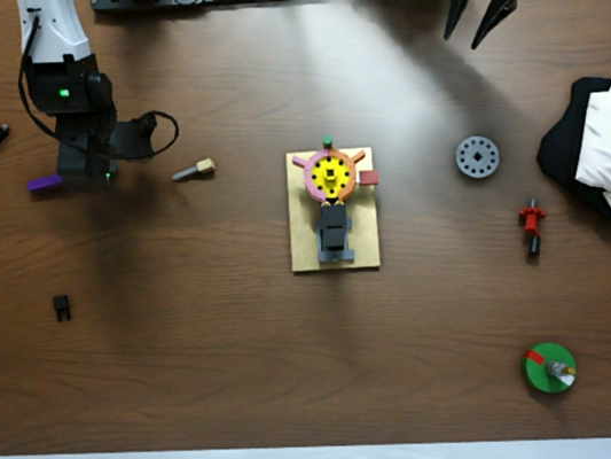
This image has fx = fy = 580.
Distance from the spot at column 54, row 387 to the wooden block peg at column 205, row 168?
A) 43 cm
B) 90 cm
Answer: A
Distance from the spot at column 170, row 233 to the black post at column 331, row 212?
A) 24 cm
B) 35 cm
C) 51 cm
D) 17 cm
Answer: B
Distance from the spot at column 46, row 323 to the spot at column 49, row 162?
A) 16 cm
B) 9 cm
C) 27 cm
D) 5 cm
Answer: C
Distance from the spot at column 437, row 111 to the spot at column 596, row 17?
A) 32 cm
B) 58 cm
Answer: A
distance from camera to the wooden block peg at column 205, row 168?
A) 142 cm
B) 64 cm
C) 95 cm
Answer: C
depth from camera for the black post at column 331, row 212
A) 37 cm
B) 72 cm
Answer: B
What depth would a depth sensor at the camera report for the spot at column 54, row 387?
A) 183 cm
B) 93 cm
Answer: B
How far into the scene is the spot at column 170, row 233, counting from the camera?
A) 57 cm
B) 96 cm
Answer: B
